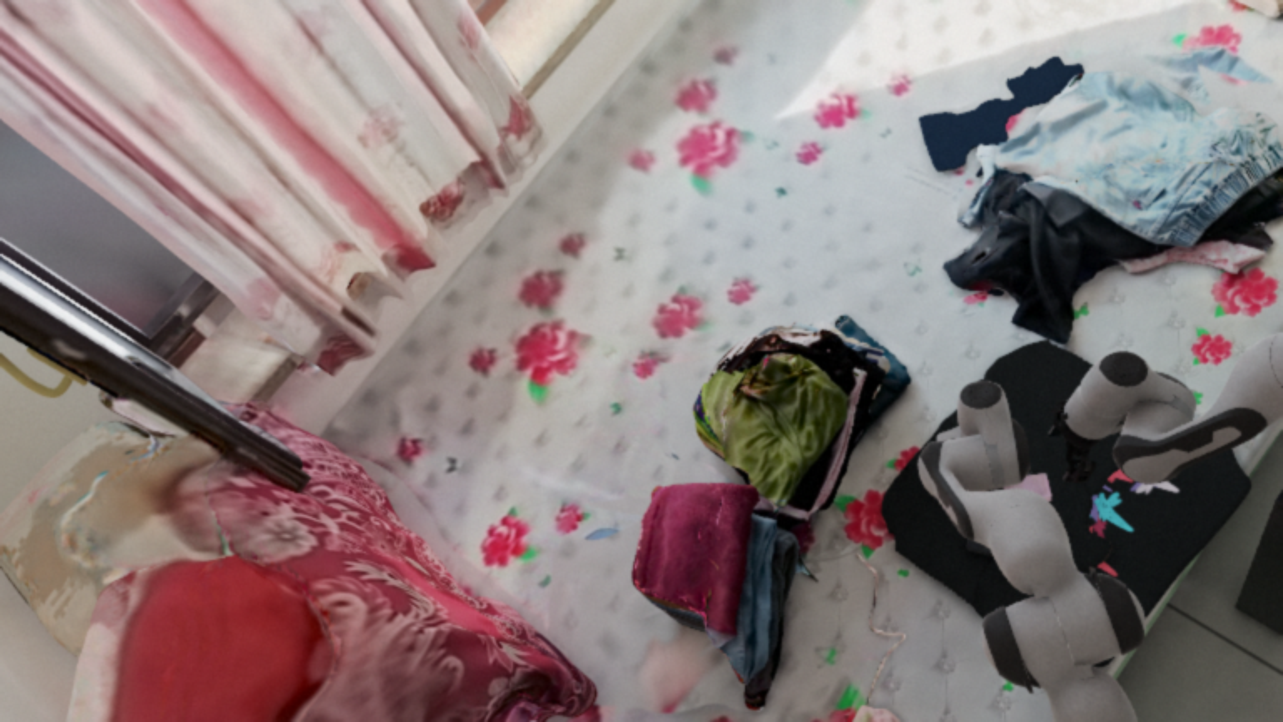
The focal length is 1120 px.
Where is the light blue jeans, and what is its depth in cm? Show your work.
Location: (1116, 161)
Edges: (1032, 123), (1249, 190)
Size in the image = sqrt((1249 - 1032)^2 + (190 - 123)^2) = 227 px
Physical size ≈ 48.0 cm
Distance = focal length * physical size / size in the image = 1120 * 48.0 / 227 = 236.8 cm
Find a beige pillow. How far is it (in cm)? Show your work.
Location: (147, 505)
Edges: (41, 621), (199, 424)
Size in the image = sqrt((199 - 41)^2 + (621 - 424)^2) = 253 px
Physical size ≈ 44.7 cm
Distance = focal length * physical size / size in the image = 1120 * 44.7 / 253 = 197.9 cm
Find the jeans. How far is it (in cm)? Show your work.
Location: (754, 619)
Edges: (738, 678), (775, 520)
Size in the image = sqrt((775 - 738)^2 + (678 - 520)^2) = 162 px
Physical size ≈ 30.9 cm
Distance = focal length * physical size / size in the image = 1120 * 30.9 / 162 = 213.6 cm
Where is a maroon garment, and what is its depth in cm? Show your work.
Location: (677, 550)
Edges: (636, 547), (746, 569)
Size in the image = sqrt((746 - 636)^2 + (569 - 547)^2) = 112 px
Physical size ≈ 22.9 cm
Distance = focal length * physical size / size in the image = 1120 * 22.9 / 112 = 229.0 cm
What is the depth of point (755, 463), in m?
2.258
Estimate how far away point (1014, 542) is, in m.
1.588
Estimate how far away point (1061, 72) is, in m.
2.720
